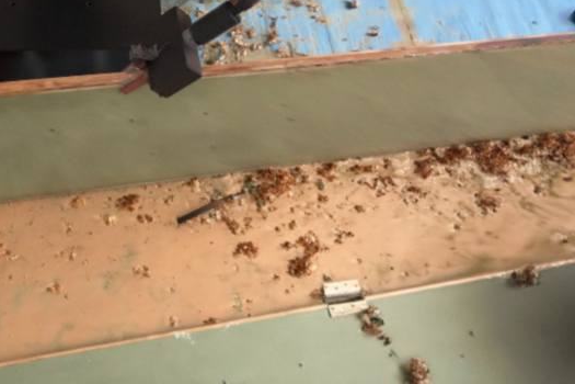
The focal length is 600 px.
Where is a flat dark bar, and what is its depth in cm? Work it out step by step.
Position in the image: (193, 214)
Edges: (177, 221), (244, 190)
Apparent size = sqrt((244 - 177)^2 + (221 - 190)^2) = 74 px
Actual size: about 18.8 cm
Distance = focal length * actual size / apparent size = 600 * 18.8 / 74 = 152.4 cm
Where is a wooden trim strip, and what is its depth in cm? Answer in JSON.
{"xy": [369, 57], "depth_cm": 123.1}
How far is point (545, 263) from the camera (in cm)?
150.7
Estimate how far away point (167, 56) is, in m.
1.079
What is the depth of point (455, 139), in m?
1.654
